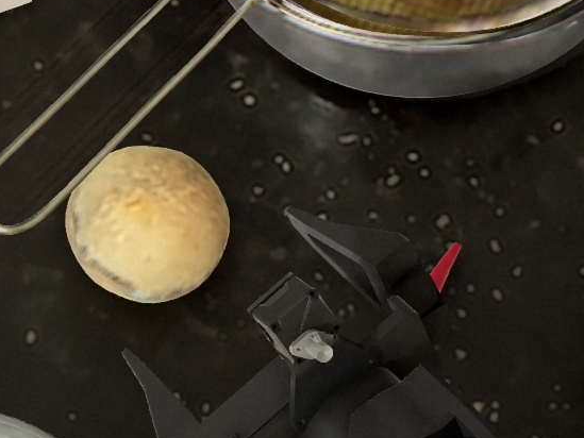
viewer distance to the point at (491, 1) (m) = 1.3
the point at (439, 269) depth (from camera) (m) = 1.4
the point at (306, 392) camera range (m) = 1.2
